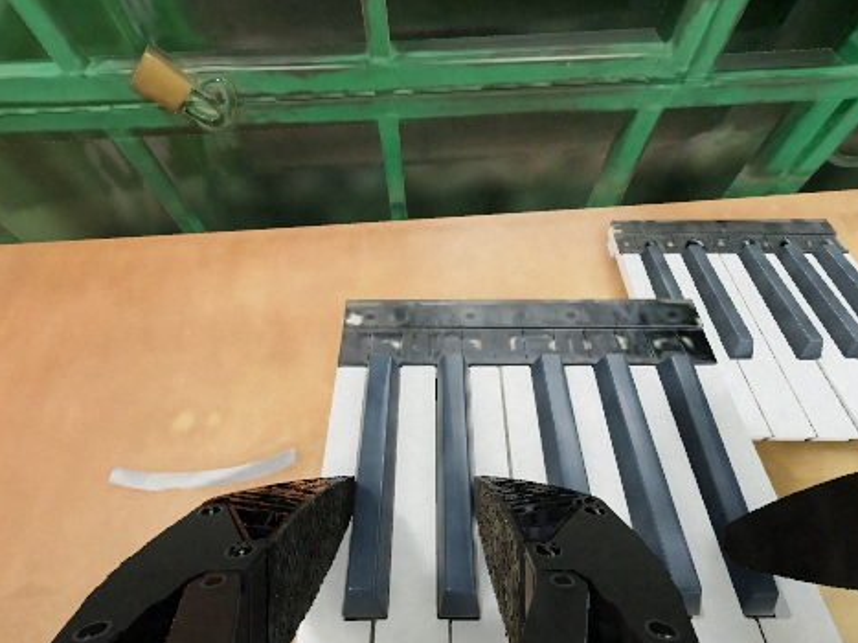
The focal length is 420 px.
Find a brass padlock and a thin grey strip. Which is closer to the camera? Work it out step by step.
Brass padlock: pixel (164, 79), depth: about 30.0 cm
Thin grey strip: pixel (135, 480), depth: about 25.0 cm
Comparison: 25.0 < 30.0
Closer: thin grey strip
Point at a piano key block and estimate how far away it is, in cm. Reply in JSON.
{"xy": [761, 309], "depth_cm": 27.4}
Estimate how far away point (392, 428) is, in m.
0.160
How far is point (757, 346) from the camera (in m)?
0.257
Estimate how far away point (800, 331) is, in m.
0.253
